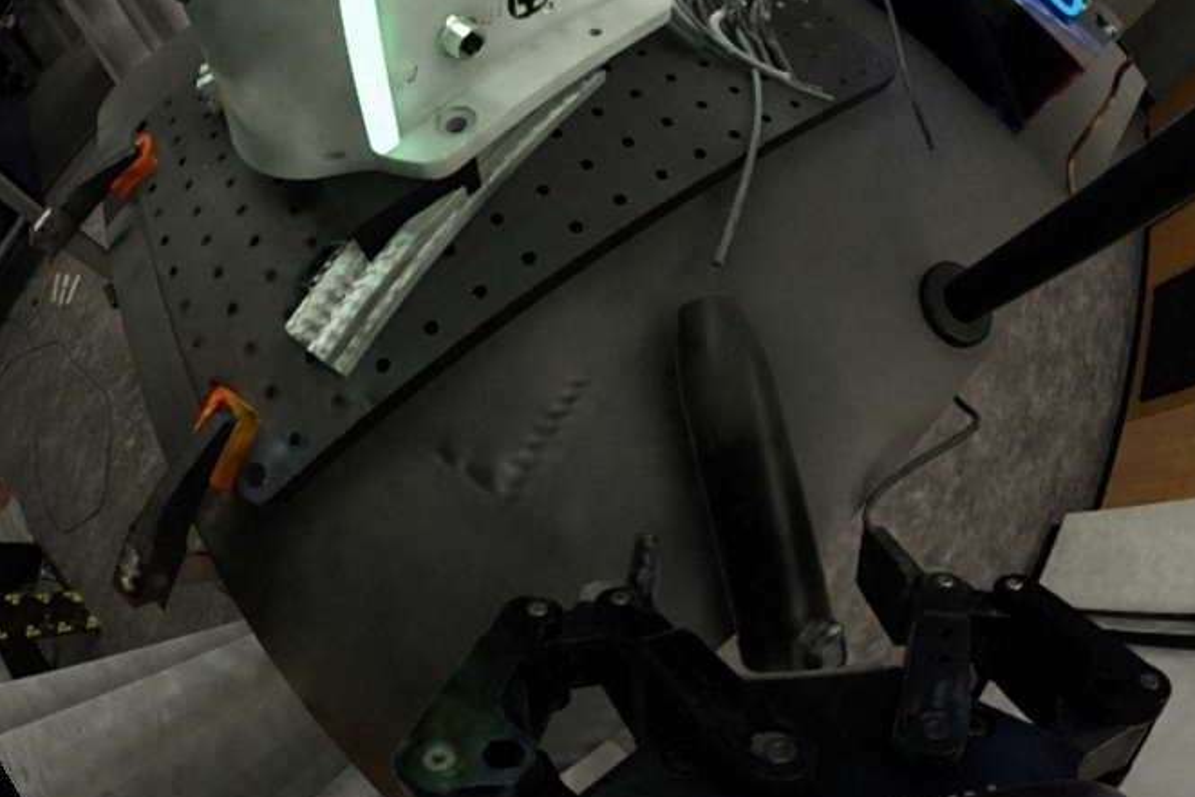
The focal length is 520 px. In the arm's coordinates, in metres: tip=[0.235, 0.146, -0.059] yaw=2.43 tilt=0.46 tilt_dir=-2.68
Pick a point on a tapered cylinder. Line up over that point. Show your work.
Tapered cylinder: pixel (765, 613)
Where the gripper would land: (738, 550)
Offset right in the image ≈ 0.010 m
Offset up in the image ≈ -0.023 m
Image right, in the arm's axes = (cos(yaw), sin(yaw)) = (cos(2.43), sin(2.43)) = (-0.757, 0.653)
Image up, in the arm's axes = (-sin(yaw), cos(yaw)) = (-0.653, -0.757)
Move = offset right × image right + offset up × image up = 0.010 × (-0.757, 0.653) + (-0.023) × (-0.653, -0.757) = (0.007, 0.024) m
Target = tip + move = (0.235, 0.146) + (0.007, 0.024) = (0.242, 0.170) m
Distance to move = √(0.007² + 0.024²) = 0.025 m
Lined up already (within 0.02 m)? 0.025 ≥ 0.02, so no
